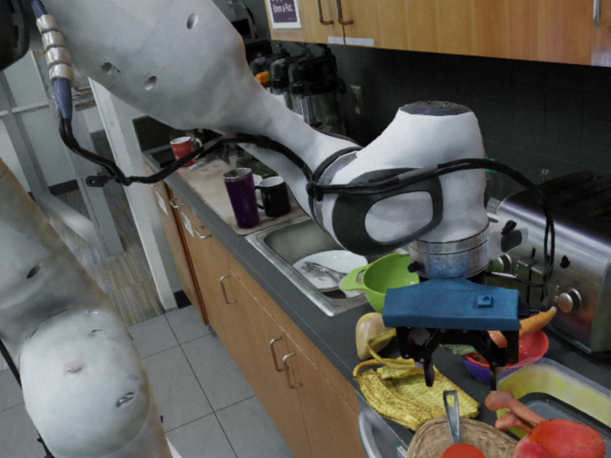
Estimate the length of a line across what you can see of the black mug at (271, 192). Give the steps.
True size ≈ 12.6 cm
Endpoints: (269, 177), (275, 217)
Apparent size = √((275 - 269)² + (217 - 177)²) = 40 px
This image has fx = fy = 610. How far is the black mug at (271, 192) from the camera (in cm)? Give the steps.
Depth = focal length · true size / apparent size = 610 · 12.6 / 40 = 192.2 cm
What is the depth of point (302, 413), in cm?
165.9
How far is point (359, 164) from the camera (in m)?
0.576
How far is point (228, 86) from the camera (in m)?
0.499
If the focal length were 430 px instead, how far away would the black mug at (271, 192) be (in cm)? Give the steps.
Depth = focal length · true size / apparent size = 430 · 12.6 / 40 = 135.4 cm
